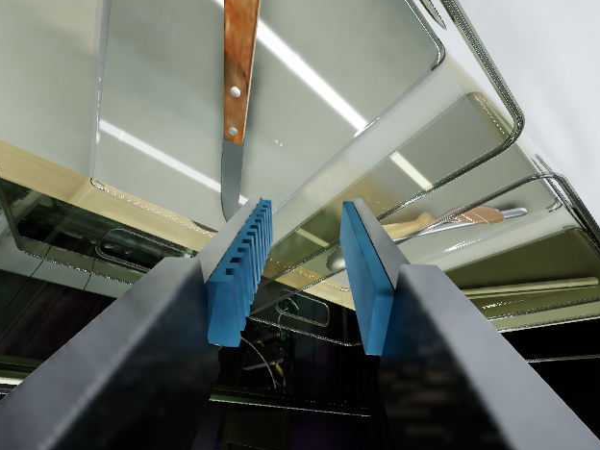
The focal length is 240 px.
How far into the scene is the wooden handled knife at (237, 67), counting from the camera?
0.127 m.
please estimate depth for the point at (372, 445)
1.013 m.
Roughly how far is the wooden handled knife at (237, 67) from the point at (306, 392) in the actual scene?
1.276 m.
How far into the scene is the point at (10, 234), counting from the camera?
0.999 m.
